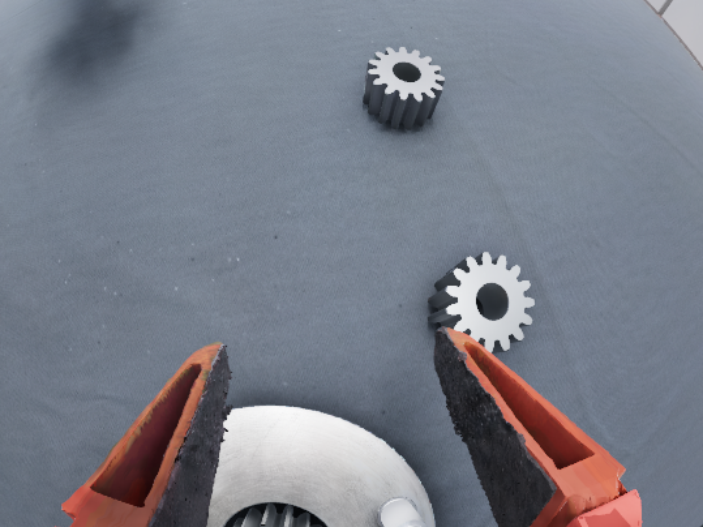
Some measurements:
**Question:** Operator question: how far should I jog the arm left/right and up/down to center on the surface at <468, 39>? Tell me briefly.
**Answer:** Jog 4.4in to the right and 4.9in up.

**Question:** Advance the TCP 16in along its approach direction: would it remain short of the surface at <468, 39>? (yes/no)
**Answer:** No.

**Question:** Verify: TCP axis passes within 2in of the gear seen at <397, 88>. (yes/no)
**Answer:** No.

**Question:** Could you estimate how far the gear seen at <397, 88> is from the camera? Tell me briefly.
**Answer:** The depth is 6.8in.

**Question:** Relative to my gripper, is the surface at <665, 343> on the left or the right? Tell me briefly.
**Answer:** The answer is right.

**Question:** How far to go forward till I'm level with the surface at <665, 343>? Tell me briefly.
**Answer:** Something like 1.3in.

